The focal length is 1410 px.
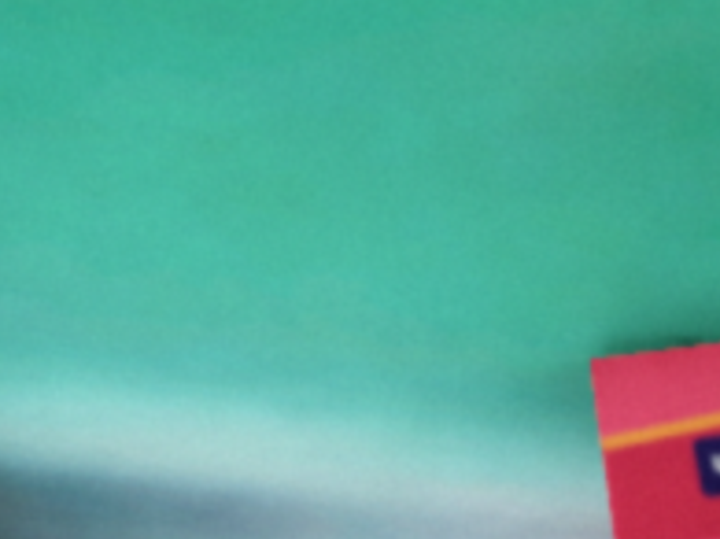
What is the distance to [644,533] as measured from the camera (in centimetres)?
26.7

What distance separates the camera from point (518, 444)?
1.054 feet

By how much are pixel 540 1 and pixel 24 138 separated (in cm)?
9.5

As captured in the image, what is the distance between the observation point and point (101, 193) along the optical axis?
26.3cm

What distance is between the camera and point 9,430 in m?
0.318

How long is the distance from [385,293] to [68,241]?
0.063 metres

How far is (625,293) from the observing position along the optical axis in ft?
0.928

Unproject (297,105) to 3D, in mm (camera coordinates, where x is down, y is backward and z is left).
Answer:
(-29, -247, 11)

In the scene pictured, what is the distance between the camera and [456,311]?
0.287 metres

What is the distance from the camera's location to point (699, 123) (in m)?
0.250

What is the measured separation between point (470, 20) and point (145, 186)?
70 millimetres

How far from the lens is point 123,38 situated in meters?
0.236

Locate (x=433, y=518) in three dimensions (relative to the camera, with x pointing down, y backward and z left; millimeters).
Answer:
(61, -344, -18)

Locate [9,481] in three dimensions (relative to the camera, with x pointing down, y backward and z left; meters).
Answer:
(0.050, -0.333, 0.083)

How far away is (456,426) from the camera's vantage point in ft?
1.037
